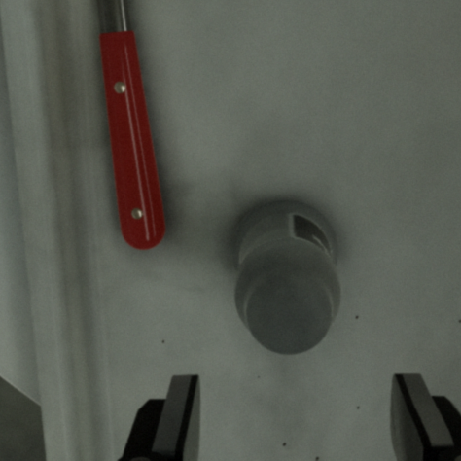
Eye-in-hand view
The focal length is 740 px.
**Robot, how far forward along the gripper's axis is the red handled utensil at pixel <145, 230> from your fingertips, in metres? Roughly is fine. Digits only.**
0.10

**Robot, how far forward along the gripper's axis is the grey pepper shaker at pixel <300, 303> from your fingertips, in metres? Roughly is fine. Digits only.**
0.04

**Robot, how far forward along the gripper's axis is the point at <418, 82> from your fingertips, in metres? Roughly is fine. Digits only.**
0.11

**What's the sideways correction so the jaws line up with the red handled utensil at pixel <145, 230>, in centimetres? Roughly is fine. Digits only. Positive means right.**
-6

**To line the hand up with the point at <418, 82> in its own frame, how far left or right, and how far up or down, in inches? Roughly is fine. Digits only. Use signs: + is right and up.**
2, 3

